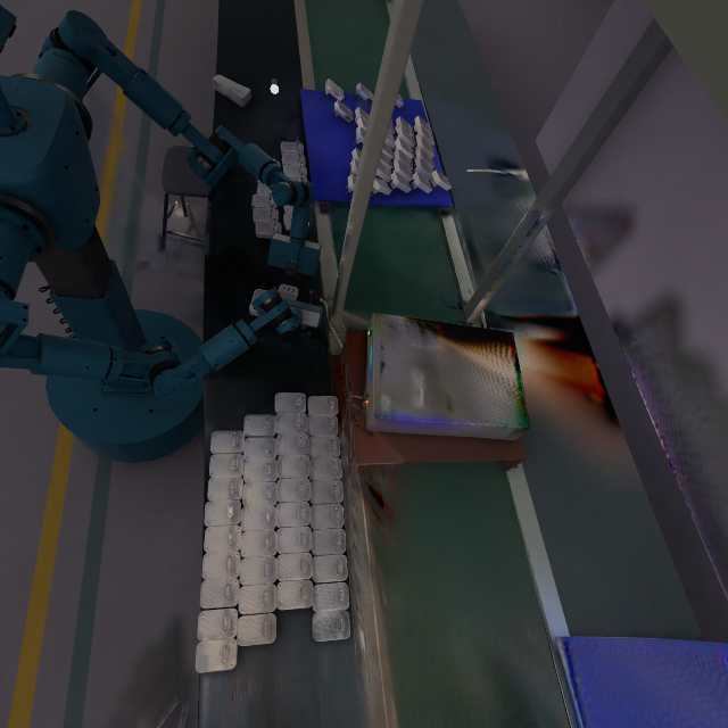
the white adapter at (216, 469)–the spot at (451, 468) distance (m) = 0.6
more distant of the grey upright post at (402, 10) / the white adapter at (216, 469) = white adapter
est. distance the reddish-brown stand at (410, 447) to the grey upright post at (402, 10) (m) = 0.9
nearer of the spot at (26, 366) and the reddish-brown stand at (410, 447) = spot at (26, 366)
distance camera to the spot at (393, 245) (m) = 1.7
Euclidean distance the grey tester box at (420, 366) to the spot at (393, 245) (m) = 0.7
